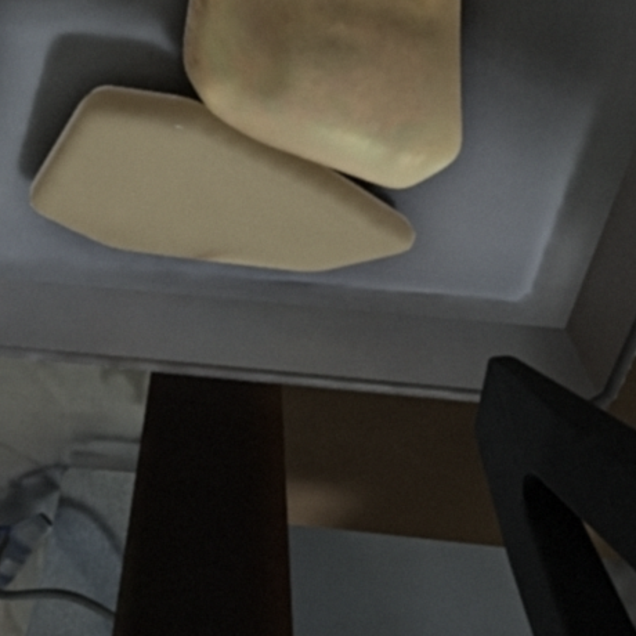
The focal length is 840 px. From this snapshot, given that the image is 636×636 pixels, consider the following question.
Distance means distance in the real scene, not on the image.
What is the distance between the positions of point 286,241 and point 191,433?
0.089 metres

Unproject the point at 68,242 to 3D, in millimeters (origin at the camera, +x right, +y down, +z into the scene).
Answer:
(-56, -17, 186)

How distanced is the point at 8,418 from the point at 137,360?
102.5 cm

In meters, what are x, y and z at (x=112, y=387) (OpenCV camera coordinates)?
(-0.268, 0.091, 1.098)

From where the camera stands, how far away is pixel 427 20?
14.5 cm

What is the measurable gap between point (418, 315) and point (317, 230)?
0.043m

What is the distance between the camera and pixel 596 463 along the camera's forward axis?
0.310ft

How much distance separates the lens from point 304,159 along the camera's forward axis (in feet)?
0.542

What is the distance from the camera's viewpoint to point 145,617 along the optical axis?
0.198 metres

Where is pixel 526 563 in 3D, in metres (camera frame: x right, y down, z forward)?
(0.024, 0.029, 0.113)

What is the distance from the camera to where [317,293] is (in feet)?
0.652

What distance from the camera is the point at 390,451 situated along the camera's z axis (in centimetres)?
78.7

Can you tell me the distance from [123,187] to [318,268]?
0.046m

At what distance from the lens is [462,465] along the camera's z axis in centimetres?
80.1

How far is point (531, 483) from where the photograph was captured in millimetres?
112

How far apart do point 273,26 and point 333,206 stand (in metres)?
0.039

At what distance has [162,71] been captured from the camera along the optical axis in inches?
6.36
